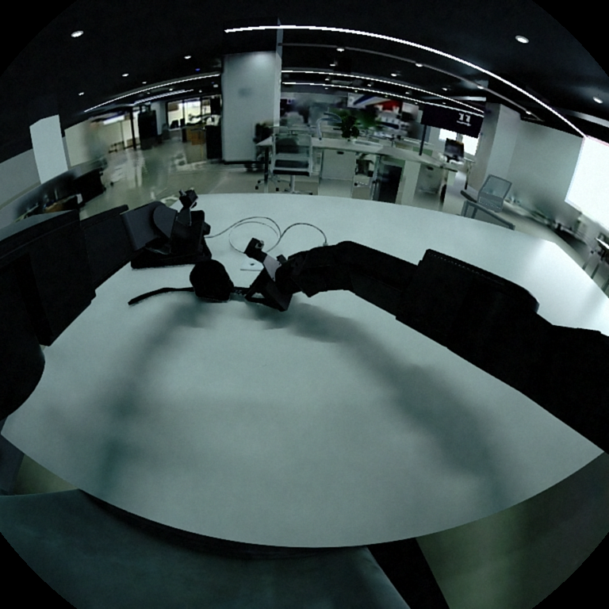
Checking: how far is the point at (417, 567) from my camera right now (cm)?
45.2 cm
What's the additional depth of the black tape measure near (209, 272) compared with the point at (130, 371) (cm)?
11.0 cm
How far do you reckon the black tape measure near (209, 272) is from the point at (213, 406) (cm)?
26.9 cm
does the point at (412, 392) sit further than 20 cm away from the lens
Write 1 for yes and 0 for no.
1
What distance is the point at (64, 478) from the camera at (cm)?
22.2 cm
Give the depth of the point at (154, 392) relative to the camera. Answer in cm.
37.7 cm
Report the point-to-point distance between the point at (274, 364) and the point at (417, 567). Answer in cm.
80.2 cm
